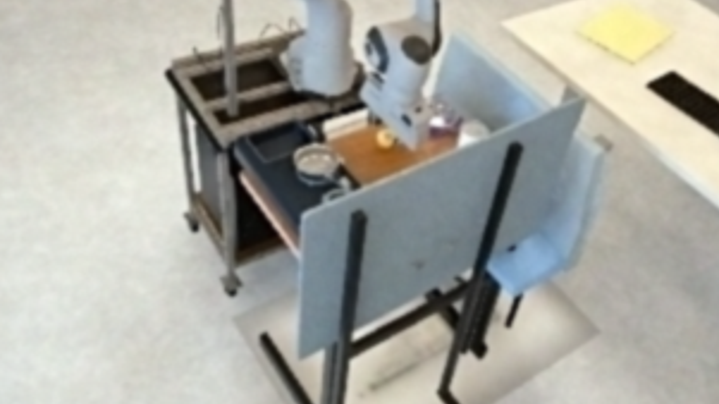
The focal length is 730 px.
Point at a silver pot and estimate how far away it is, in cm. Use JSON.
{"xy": [311, 166], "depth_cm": 161.6}
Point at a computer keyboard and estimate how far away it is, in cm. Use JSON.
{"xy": [715, 111], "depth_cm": 201.5}
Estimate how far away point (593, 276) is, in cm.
248.9
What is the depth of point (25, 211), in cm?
233.2
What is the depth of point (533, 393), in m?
2.127
